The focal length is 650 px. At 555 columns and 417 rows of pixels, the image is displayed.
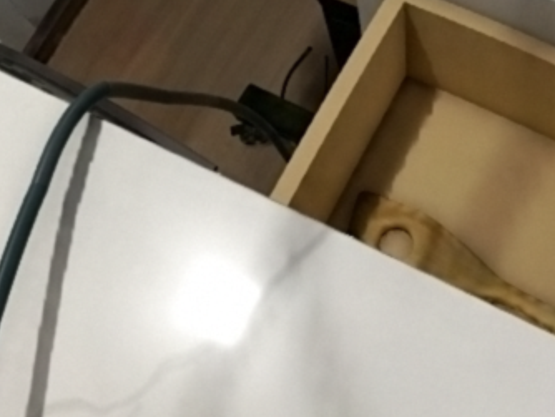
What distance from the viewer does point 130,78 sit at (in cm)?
139.1

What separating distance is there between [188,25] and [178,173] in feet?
3.942

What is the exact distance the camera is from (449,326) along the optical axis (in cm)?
23.4

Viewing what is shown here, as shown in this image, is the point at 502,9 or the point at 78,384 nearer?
the point at 78,384

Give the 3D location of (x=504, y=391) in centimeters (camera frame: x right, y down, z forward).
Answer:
(8.3, 6.8, 22.3)

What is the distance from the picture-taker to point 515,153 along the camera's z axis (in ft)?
1.495

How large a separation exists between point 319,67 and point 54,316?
110.3 centimetres

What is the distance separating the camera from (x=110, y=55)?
4.663ft

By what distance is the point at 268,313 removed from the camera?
0.250 meters

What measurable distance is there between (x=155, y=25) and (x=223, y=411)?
1.301m

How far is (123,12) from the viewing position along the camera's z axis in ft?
4.760

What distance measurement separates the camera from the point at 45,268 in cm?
27.6

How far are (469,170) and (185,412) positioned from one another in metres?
0.298

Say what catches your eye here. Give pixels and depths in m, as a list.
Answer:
- dark cable (55, 152): 0.267 m
- drawer (504, 85): 0.422 m

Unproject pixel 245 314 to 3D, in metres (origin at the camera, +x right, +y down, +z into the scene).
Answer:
(-0.013, 0.041, 0.252)

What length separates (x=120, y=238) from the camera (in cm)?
27.2
